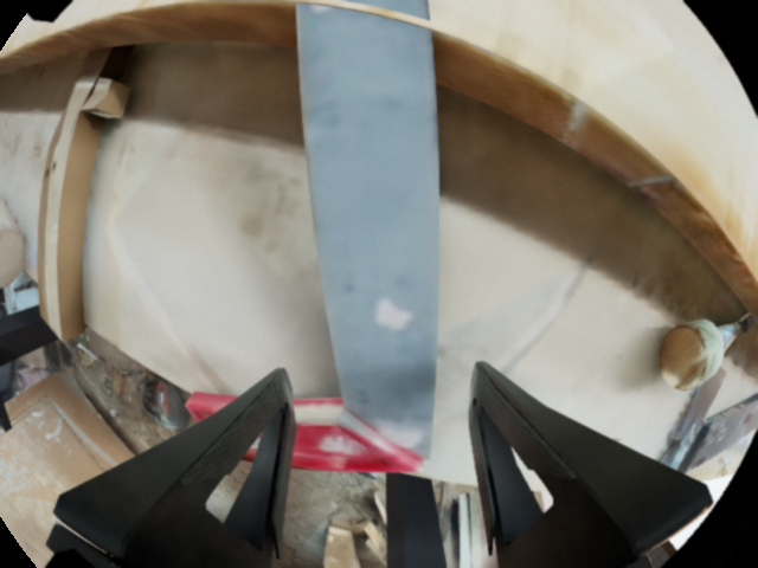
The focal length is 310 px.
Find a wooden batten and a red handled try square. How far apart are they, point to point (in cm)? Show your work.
Wooden batten: at (65, 294), depth ≈ 11.5 cm
Red handled try square: at (365, 282), depth ≈ 9.7 cm
Offset across the image ≈ 18.4 cm
Depth offset = 11.5 − 9.7 = 1.8 cm
Straight-line distance = √(offset across the image² + depth offset²) = √(18.4² + 1.8²) = 18.5 cm
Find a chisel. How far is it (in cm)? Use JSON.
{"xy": [688, 342], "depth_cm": 11.1}
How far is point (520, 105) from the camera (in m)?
0.09
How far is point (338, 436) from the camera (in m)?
0.13
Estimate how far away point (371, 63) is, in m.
0.07
